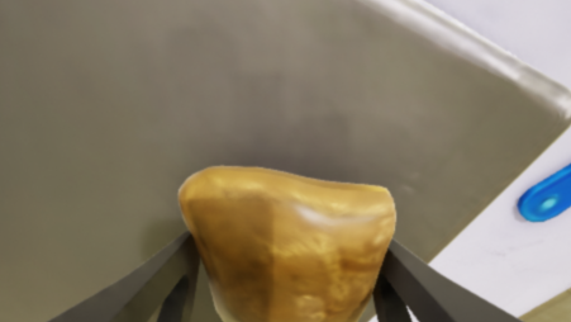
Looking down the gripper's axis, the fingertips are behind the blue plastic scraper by 13.2 centimeters.
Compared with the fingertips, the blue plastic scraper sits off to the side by 22.0 centimeters right.
